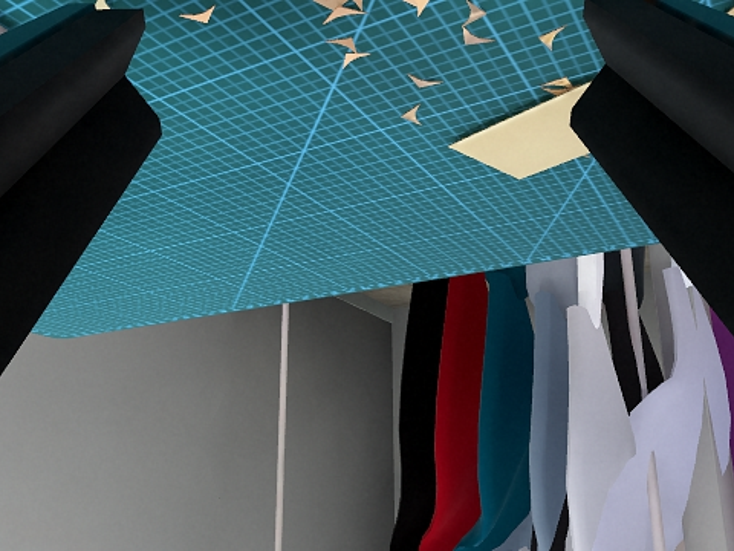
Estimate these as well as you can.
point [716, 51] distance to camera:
0.084 m.
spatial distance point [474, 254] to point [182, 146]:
0.162 m.
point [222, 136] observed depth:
0.253 m.
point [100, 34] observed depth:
0.099 m.
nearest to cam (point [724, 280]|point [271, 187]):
Point [724, 280].
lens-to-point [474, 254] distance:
0.368 m.
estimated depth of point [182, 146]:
0.259 m.
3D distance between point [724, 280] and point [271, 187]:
0.232 m.
